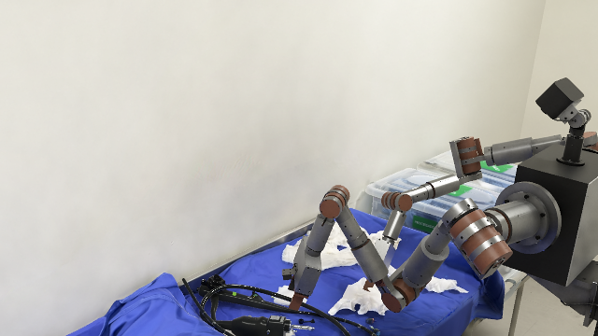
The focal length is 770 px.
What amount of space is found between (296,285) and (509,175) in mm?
1500

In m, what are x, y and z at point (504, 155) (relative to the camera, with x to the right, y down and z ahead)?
(0.654, -0.040, 2.469)

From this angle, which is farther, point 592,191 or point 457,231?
point 592,191

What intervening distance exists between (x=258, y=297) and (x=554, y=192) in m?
0.885

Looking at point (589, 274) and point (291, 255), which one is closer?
point (589, 274)

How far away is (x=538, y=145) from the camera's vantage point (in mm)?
2432

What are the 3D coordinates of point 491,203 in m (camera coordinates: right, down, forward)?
(0.706, 0.129, 2.846)

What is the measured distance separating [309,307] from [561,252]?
72.9 cm

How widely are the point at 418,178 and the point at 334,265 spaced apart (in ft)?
2.042

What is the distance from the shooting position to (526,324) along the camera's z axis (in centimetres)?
402.3

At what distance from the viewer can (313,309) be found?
224.8 cm

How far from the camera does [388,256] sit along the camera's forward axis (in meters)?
2.345

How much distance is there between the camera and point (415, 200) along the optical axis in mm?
2442

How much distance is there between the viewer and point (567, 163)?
1.976 m

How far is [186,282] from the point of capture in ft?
7.228

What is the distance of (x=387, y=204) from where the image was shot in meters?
2.442

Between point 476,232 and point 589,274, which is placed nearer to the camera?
point 476,232
